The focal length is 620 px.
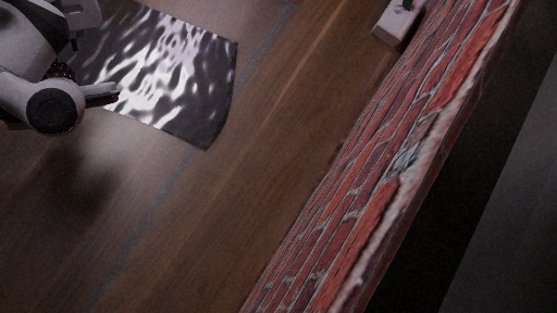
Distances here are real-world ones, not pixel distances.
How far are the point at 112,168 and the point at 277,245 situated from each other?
387 mm

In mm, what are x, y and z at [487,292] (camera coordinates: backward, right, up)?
(-2014, 680, -444)

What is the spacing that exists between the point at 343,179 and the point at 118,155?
1.758ft

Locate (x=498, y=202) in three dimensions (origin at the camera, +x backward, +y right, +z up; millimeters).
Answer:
(-2331, 828, -174)

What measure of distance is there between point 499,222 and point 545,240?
1.154 ft

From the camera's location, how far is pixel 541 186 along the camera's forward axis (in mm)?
2101

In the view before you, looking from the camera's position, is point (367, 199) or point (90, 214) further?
point (90, 214)

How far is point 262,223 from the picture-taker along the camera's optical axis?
134.0 cm

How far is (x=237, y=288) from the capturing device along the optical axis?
1.29 meters

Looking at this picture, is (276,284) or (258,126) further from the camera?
(258,126)

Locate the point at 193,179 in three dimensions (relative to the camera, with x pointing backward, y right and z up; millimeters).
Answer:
(-1336, -184, -50)

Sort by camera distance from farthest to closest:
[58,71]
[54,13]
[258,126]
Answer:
[258,126] → [58,71] → [54,13]

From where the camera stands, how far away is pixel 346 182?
996mm

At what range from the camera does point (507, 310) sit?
72.75 inches

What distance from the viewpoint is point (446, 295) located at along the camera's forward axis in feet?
7.49

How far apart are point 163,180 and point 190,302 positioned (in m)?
0.26

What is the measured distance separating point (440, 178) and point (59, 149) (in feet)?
5.12

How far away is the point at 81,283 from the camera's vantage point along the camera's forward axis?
4.054 ft

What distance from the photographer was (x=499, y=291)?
1.95m

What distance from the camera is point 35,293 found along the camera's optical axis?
121.4 centimetres

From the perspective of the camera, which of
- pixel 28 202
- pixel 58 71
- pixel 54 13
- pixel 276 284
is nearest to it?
pixel 54 13

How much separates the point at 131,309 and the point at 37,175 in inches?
13.21
